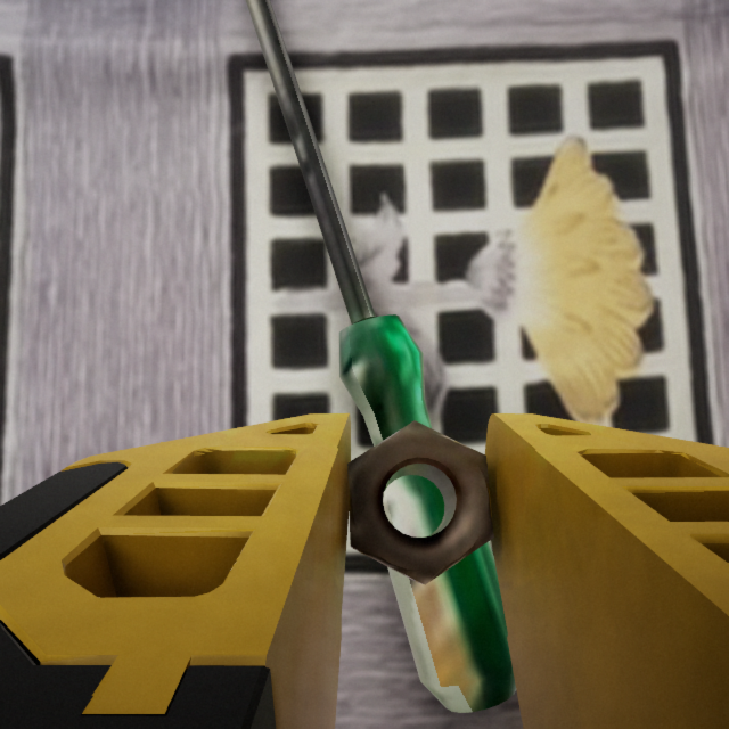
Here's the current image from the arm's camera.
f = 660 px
(1) distance from camera to the green screwdriver at (392, 351)?
Solution: ~14.4 cm.
(2) What depth does the camera see the large brown nut at (474, 530) at?
Solution: ~8.4 cm.
(3) Say the depth of pixel (556, 558).
Solution: ~6.3 cm.
(4) How far from the camera would you say pixel (256, 582) is?
Solution: ~3.9 cm.
(5) Estimate depth: pixel (491, 486).
Solution: ~9.1 cm.
(6) Pixel (493, 652) — depth?
Solution: ~13.3 cm.
